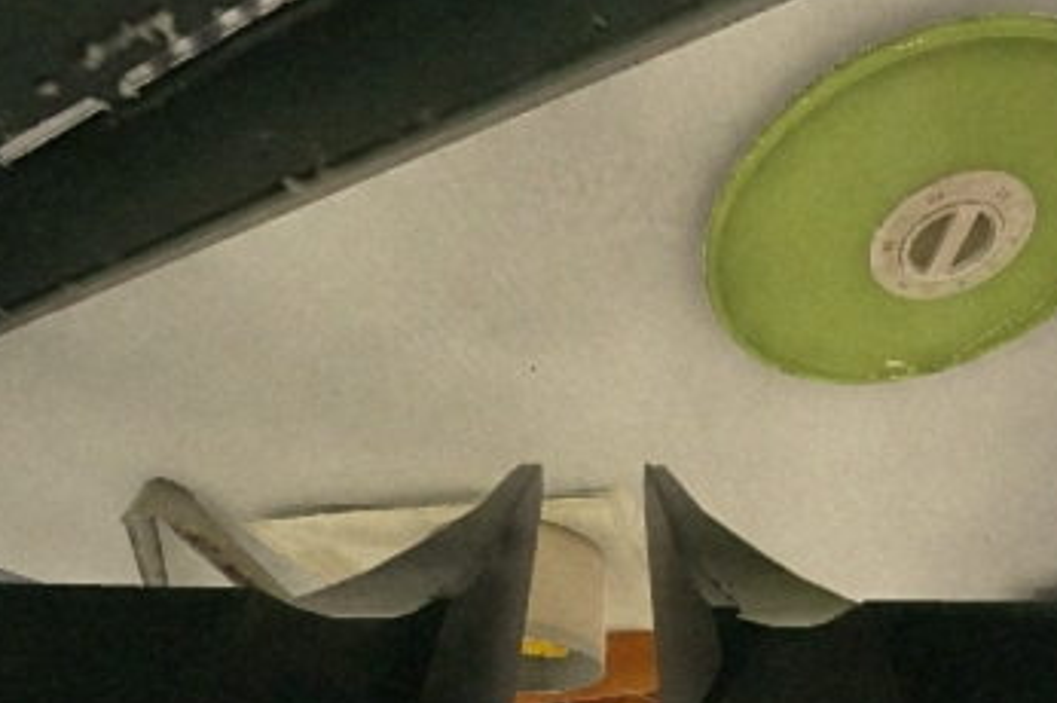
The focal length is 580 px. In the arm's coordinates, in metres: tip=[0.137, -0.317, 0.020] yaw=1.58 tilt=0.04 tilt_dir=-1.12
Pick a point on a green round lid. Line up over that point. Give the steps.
Green round lid: at (832, 242)
Spot straight below the gripper: (606, 260)
Error right in the picture: about 0.068 m
Error up in the picture: about 0.017 m
Picture right, in the arm's axes = (cos(yaw), sin(yaw)) = (cos(1.58), sin(1.58)) = (-0.009, 1.000)
Picture up, in the arm's axes = (-sin(yaw), cos(yaw)) = (-1.000, -0.009)
Move = error right * picture right + error up * picture up = 0.068 * (-0.009, 1.000) + 0.017 * (-1.000, -0.009) = (-0.018, 0.068) m
Target = tip + move = (0.137, -0.317) + (-0.018, 0.068) = (0.119, -0.249) m
Length of the move = sqrt((-0.018)^2 + 0.068^2) = 0.070 m
Lined up before the move (within 0.02 m)? 0.070 >= 0.02, so no
